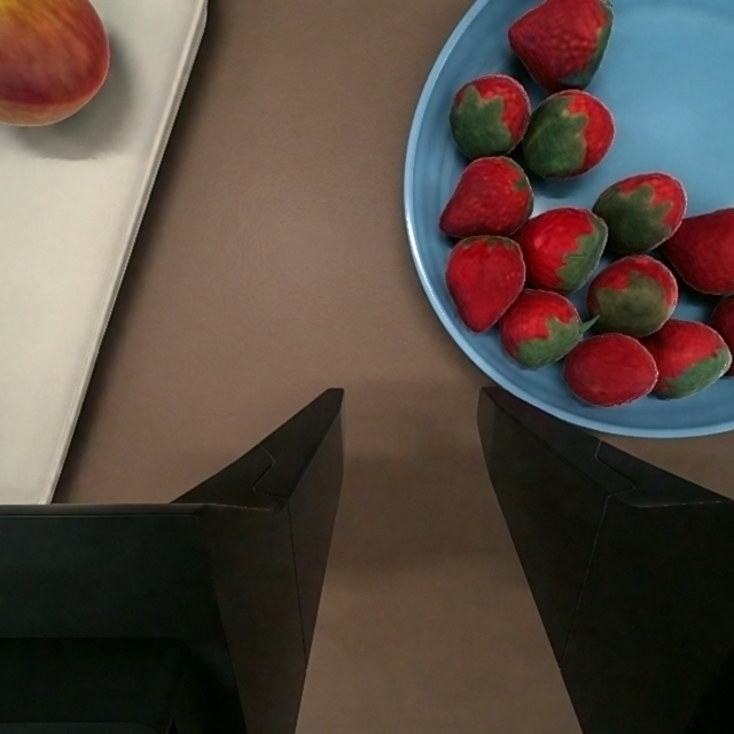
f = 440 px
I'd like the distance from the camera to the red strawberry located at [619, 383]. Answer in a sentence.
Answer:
I'd estimate 16.5 centimetres.
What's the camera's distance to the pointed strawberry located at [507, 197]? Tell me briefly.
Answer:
Looks like 16.8 centimetres.
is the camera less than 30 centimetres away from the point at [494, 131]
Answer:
Yes
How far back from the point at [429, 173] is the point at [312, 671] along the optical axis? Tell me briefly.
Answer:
Around 4.4 centimetres deeper.
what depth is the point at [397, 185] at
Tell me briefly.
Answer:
Roughly 20.7 centimetres from the viewpoint.
